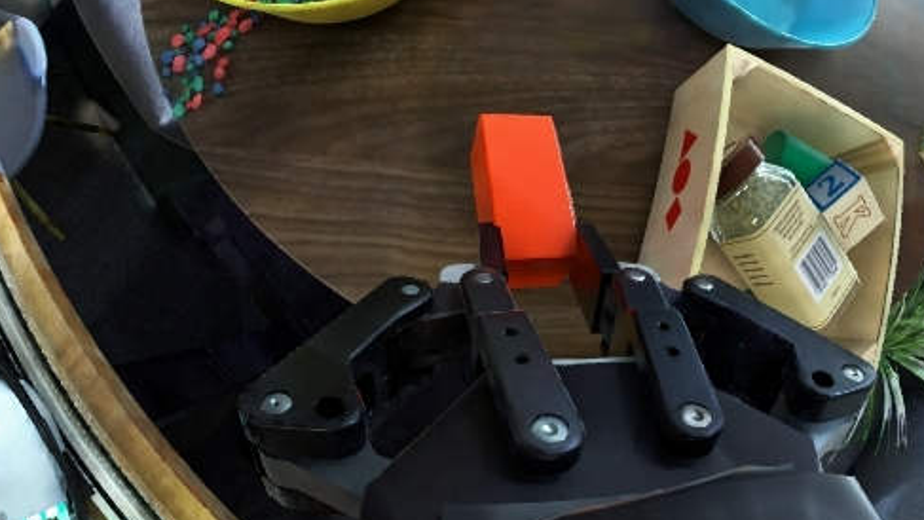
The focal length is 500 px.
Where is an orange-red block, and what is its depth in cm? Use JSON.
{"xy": [503, 162], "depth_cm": 17.7}
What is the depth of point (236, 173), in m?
0.25
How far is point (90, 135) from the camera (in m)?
1.33
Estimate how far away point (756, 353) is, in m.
0.10
